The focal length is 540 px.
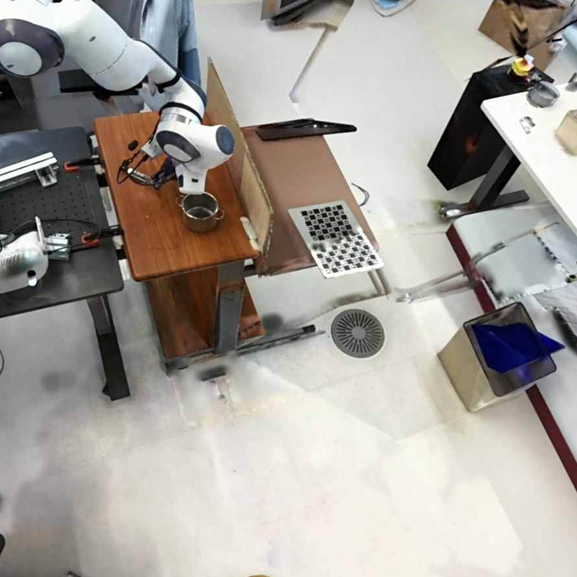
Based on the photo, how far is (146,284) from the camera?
2.194 metres

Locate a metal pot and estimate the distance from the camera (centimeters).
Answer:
(205, 222), 147.5 centimeters

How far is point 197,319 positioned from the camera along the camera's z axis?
2.145 meters

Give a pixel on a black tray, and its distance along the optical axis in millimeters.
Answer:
[316, 128], 1956 millimeters

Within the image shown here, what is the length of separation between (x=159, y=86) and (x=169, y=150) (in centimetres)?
14.3

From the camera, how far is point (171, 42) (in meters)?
1.919

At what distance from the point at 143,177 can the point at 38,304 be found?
46.2 centimetres

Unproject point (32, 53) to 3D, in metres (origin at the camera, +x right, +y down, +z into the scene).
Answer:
(-0.445, -0.407, 0.959)

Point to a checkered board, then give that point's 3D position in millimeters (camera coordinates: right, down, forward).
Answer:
(341,252), at (162, -108, 1653)

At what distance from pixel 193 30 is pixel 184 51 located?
7.9 cm

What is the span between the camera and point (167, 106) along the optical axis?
1.286 metres

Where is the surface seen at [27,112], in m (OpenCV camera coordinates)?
(-0.982, -0.662, 2.068)

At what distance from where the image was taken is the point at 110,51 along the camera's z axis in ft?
3.442

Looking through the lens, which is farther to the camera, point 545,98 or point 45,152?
point 545,98

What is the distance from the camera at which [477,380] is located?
204.4 cm

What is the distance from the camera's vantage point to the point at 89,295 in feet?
4.553

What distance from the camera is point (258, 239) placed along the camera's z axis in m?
1.524

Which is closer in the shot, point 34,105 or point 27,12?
point 27,12

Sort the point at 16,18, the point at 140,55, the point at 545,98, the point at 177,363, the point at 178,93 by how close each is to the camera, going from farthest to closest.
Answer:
1. the point at 545,98
2. the point at 177,363
3. the point at 178,93
4. the point at 140,55
5. the point at 16,18

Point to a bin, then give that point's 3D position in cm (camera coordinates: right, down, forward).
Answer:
(495, 344), at (79.6, 21.5, 207.9)

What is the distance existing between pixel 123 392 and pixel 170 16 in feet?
4.317
